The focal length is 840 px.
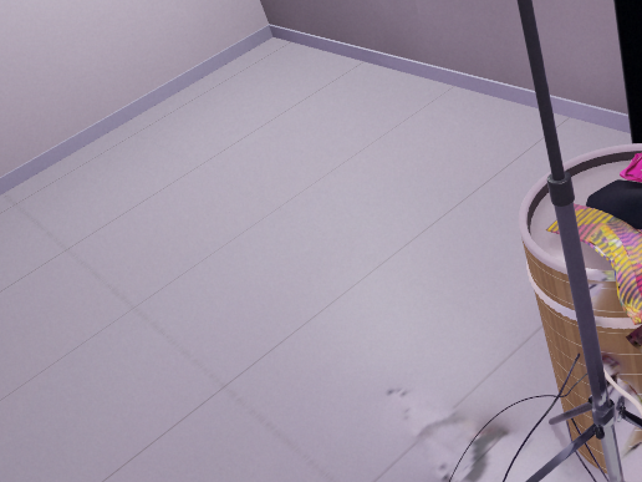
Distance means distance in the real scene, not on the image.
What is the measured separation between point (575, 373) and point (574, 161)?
425 mm

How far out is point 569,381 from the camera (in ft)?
5.437

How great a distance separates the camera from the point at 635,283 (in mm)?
1360

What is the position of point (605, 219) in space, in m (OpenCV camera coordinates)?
(0.503, -0.037, 1.431)

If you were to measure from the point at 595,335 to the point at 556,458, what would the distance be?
0.305 meters

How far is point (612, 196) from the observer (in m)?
1.489

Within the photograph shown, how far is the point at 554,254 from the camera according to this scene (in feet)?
4.931

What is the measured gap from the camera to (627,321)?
1426 millimetres

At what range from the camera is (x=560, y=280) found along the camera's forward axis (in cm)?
146.2

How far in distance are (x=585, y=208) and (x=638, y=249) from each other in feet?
0.512

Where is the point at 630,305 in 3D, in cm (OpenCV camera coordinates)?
(52.6, 10.9, 137.3)

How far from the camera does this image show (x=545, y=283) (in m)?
1.515

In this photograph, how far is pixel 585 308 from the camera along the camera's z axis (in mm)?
1266
